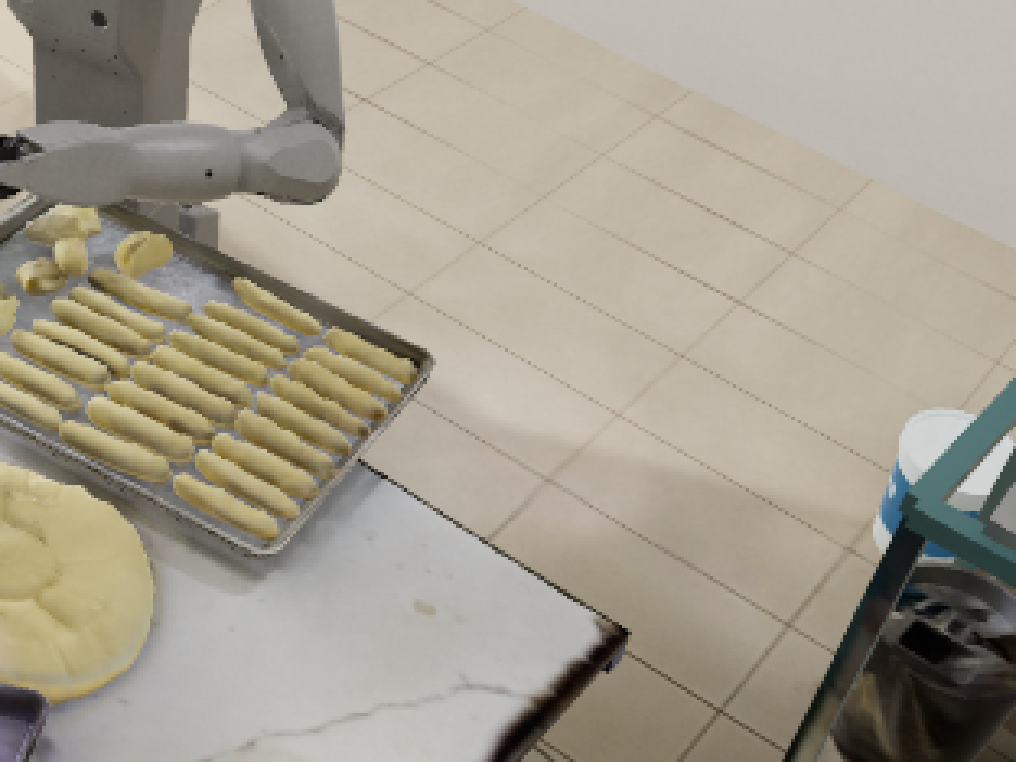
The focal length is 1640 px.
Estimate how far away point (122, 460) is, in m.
2.025
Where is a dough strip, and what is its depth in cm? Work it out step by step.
Position in the image: (138, 434)
Opposite edges: (88, 404), (191, 456)
Size in the image = √((191 - 88)² + (456 - 404)²) = 115 px
True size ≈ 15.2 cm
Depth = focal length × true size / size in the image = 1640 × 15.2 / 115 = 216.8 cm
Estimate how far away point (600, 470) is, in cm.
361.0
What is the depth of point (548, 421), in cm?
369.6
